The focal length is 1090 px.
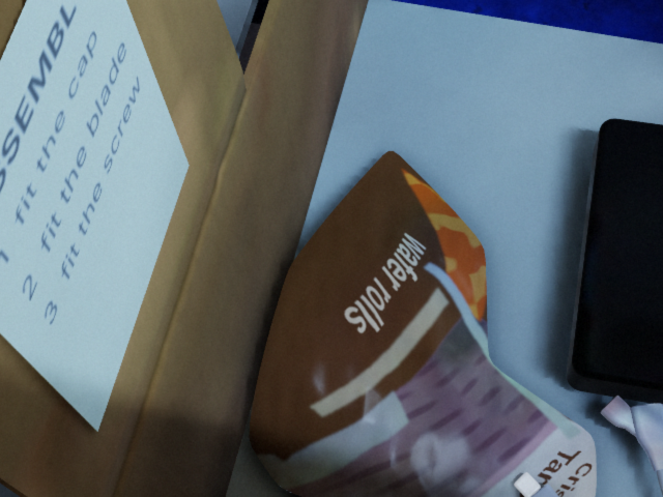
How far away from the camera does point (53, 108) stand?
267 millimetres

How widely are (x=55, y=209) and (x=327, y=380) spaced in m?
0.269

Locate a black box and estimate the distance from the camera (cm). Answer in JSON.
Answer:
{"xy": [630, 349], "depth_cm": 52.3}

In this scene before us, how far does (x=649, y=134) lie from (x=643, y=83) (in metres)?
0.064

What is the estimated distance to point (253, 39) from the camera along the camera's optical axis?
5.093ft

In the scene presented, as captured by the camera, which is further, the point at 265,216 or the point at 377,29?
the point at 377,29

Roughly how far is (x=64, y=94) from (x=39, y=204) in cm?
2.8

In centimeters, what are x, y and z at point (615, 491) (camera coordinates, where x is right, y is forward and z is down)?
(13.7, 53.0, 11.7)

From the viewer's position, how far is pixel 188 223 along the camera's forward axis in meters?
0.400

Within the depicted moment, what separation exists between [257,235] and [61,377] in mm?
210

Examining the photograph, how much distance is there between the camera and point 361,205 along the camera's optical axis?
576mm

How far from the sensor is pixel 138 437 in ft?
1.297

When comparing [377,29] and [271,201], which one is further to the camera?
[377,29]

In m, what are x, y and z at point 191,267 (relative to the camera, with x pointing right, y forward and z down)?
(-0.054, 0.420, 0.007)

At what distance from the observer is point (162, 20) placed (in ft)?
1.092

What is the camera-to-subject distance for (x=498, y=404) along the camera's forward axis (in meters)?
0.538

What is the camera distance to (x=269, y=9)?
1.525 ft
